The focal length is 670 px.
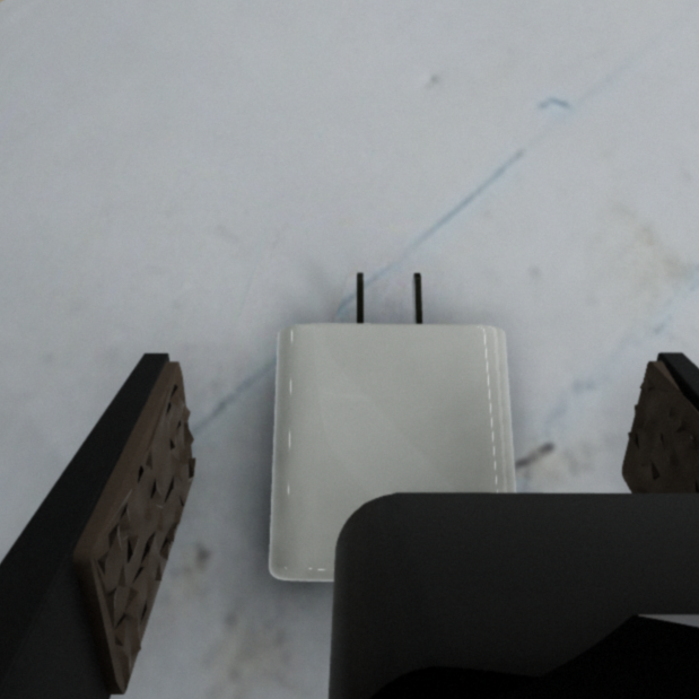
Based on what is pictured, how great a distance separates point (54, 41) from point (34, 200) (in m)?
0.050

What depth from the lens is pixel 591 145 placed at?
0.580ft

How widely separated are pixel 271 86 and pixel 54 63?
6.1cm

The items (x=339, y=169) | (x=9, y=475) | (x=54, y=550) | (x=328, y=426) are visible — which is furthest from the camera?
(x=339, y=169)

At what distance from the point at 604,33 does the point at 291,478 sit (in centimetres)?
15.3

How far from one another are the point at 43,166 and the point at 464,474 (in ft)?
0.439

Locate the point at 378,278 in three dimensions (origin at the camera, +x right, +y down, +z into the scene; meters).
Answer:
(0.007, -0.018, 0.165)

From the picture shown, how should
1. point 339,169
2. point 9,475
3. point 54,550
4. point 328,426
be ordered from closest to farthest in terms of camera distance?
point 54,550 → point 328,426 → point 9,475 → point 339,169

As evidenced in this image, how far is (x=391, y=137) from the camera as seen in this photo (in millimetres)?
177

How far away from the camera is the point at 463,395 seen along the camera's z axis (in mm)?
128

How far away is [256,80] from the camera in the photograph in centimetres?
18.3

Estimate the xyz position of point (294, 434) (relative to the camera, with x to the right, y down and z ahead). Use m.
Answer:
(-0.010, 0.016, 0.127)

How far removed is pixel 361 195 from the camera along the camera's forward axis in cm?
17.2

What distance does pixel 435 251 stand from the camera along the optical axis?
0.168 meters

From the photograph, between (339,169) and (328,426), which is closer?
(328,426)

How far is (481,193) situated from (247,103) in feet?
0.221

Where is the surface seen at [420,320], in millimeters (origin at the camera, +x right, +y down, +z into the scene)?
(15, -6, 144)

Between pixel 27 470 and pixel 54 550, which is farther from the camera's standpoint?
pixel 27 470

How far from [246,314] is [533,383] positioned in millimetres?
70

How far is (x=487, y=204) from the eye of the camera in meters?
0.172

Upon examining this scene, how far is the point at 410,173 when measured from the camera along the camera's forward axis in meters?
0.174

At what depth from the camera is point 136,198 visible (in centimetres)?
17.2

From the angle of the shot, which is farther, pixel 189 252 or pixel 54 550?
pixel 189 252
